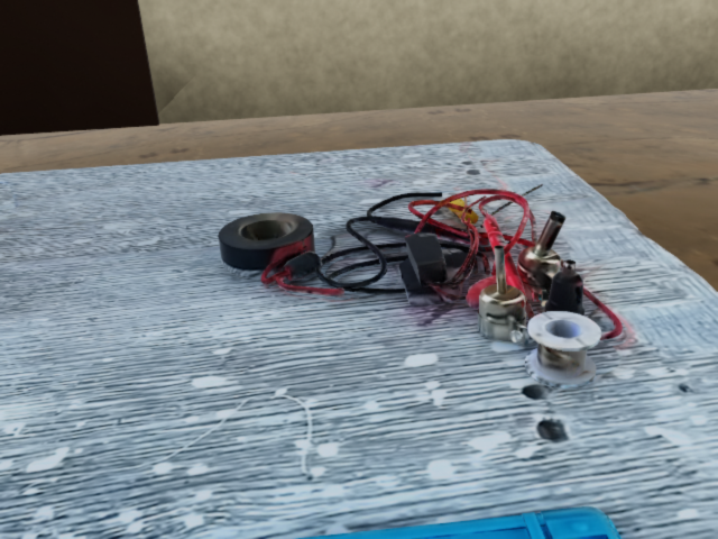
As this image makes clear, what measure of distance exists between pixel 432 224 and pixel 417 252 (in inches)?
2.49

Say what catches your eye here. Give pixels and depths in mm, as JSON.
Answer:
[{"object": "white wire spool", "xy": [555, 334], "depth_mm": 315}, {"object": "black ring", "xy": [246, 250], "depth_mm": 403}, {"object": "silver metal cylinder", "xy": [500, 318], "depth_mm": 332}]

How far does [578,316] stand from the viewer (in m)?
0.314

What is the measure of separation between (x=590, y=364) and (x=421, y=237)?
4.99 inches

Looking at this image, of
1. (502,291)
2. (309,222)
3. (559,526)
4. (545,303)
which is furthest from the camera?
(309,222)

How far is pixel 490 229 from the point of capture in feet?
1.362

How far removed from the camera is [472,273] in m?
0.400

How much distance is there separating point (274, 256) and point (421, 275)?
0.311ft

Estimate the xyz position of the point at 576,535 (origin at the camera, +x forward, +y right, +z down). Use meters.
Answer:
(0.220, 0.071, 0.087)

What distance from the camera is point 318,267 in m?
0.406

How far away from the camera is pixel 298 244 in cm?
41.1

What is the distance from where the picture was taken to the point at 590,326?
1.002 feet

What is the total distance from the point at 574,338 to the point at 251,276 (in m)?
0.199

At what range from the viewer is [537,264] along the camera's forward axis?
36.2 cm

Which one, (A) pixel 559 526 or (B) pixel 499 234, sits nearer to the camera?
(A) pixel 559 526

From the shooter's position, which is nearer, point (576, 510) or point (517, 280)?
point (576, 510)

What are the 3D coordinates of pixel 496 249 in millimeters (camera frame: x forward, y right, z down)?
(325, 67, -10)

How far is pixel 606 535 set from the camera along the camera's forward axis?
22.0 cm
